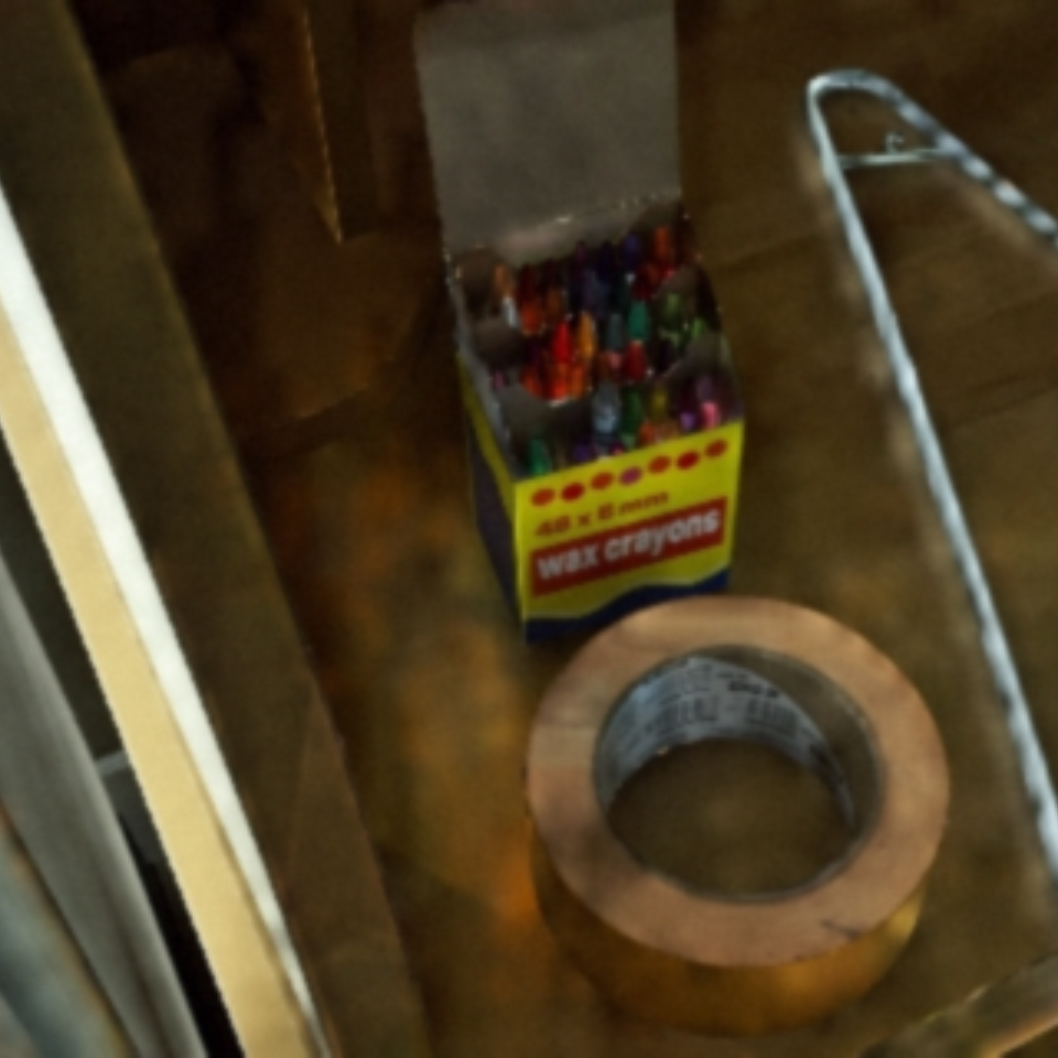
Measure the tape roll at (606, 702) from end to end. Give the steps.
Physical span ~ 12.5 cm
Endpoints: (735, 595), (735, 1037)
Apparent span = 1037 - 595 = 442 px
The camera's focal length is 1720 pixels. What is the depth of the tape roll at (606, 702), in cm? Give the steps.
Distance = focal length * physical span / apparent span = 1720 * 12.5 / 442 = 48.6 cm
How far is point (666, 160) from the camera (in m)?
0.498
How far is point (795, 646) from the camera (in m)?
0.499
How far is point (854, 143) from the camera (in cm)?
71.2
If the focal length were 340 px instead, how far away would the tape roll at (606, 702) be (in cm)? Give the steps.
Distance = focal length * physical span / apparent span = 340 * 12.5 / 442 = 9.6 cm
